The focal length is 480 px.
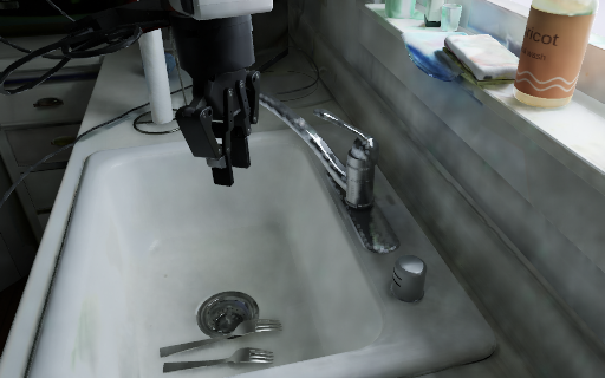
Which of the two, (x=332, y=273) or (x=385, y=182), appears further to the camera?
(x=385, y=182)

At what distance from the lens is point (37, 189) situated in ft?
5.51

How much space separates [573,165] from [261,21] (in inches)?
39.84

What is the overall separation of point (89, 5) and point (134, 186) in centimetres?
96.8

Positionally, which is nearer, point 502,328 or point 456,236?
point 502,328

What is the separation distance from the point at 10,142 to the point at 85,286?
1136 millimetres

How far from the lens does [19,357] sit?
58.8 cm

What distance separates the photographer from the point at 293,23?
5.363 feet

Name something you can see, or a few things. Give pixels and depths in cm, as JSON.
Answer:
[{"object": "faucet", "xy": [358, 204], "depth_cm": 79.1}, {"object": "orange soap pump bottle", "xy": [554, 21], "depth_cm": 48.2}, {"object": "paper towel roll", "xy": [149, 41], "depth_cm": 98.9}]

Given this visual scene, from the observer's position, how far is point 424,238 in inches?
29.28

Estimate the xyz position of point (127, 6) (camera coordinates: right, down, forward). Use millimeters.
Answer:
(-159, -166, 437)

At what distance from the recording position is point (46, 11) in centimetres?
160.5

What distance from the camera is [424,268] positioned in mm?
618

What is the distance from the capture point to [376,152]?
2.442 ft

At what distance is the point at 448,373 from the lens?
0.56 metres

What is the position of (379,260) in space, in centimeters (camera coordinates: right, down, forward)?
(11.3, 10.4, 70.1)

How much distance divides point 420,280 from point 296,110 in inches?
25.50

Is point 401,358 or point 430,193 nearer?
point 401,358
